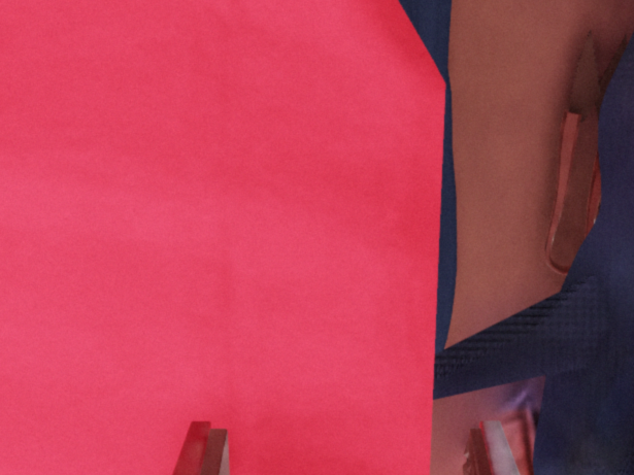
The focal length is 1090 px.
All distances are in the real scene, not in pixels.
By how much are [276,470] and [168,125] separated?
0.070 metres

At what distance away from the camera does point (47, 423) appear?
0.219m

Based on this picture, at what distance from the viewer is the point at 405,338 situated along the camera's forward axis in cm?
20.1

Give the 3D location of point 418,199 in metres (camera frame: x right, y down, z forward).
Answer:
(0.018, -0.007, 0.195)

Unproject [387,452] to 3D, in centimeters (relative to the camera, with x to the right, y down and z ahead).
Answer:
(1.3, 4.1, 20.8)

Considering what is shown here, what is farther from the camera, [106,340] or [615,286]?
[615,286]

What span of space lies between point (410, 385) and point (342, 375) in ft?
0.043

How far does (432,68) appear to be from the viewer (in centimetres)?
19.2

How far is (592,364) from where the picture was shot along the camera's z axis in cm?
43.6

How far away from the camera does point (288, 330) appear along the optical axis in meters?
0.203

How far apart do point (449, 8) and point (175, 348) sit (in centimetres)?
29.5

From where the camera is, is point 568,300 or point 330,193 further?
point 568,300

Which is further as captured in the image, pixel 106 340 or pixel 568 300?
pixel 568 300

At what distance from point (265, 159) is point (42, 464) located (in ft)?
0.265

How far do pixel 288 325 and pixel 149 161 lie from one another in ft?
0.129

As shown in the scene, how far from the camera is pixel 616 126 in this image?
0.441 metres

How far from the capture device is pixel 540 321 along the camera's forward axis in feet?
1.360

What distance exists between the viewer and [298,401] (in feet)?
0.683

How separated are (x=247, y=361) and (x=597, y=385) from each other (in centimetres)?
25.9

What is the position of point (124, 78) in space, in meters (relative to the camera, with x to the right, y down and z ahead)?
(-0.035, -0.029, 0.198)

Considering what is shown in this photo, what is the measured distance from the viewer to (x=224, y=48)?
195mm
